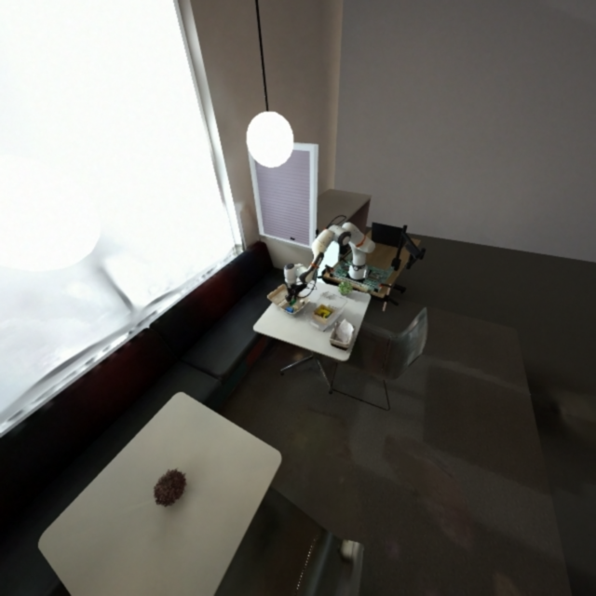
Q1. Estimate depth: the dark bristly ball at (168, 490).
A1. approx. 1.04 m

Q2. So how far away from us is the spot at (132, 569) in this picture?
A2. approx. 0.94 m

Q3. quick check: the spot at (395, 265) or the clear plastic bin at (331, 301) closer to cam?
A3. the clear plastic bin at (331, 301)

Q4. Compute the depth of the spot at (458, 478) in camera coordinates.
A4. approx. 1.70 m

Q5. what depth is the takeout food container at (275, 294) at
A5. approx. 2.10 m

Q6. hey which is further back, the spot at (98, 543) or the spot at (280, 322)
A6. the spot at (280, 322)

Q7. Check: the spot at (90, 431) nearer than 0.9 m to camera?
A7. no

